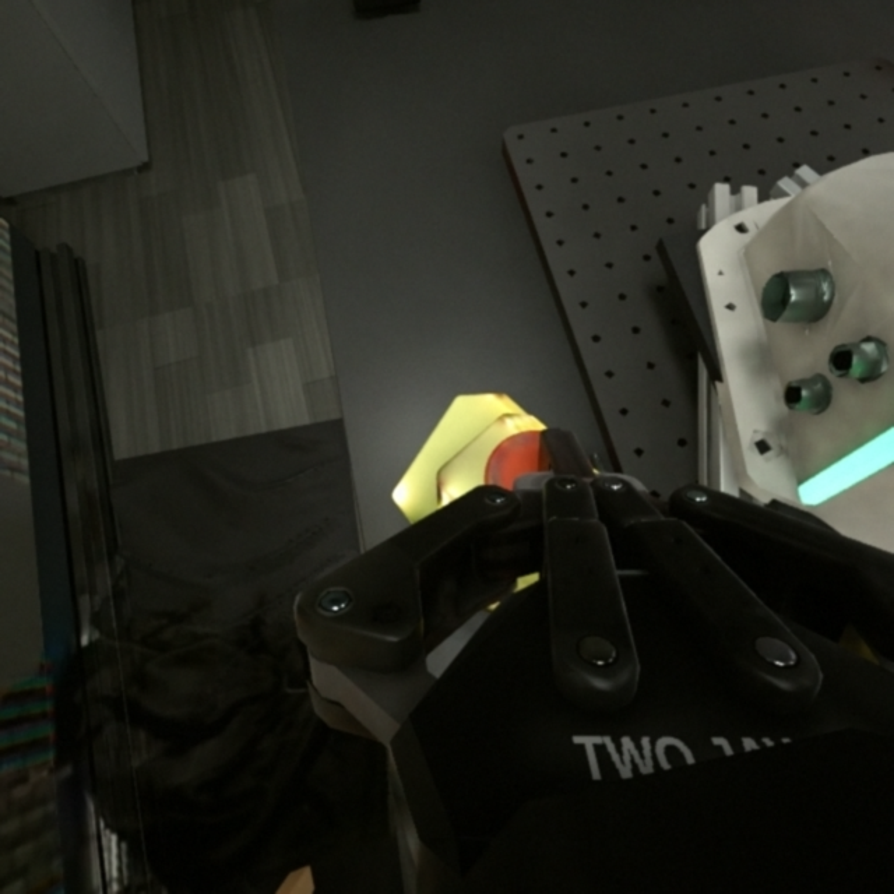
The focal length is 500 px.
**Question:** How far above or below the gripper's pointing line is the spot at 472,275 in the wrist camera image? (Unit: centimetres) Use a full sentence.
**Answer:** In the gripper's own frame, the spot at 472,275's up/down displacement from the approach line is 3.7 centimetres up.

**Question:** how far forward along the gripper's axis is the spot at 472,275 relative to the finger tips
(Unit: centimetres) Use a full sentence.
**Answer:** The along-axis distance from the fingertips to the spot at 472,275 works out to 20.7 centimetres.

**Question:** The spot at 682,405: how far in front of the fingers, along the direction the hand points? (Unit: centimetres) Use a full sentence.
**Answer:** The along-axis distance from the fingertips to the spot at 682,405 works out to 12.0 centimetres.

**Question:** what depth is the spot at 627,425 at
(Unit: centimetres) Use a full sentence.
**Answer:** The spot at 627,425 is at a depth of 28.6 centimetres.

**Question:** Relative to the TCP, is the spot at 627,425 off to the right?
**Answer:** Yes

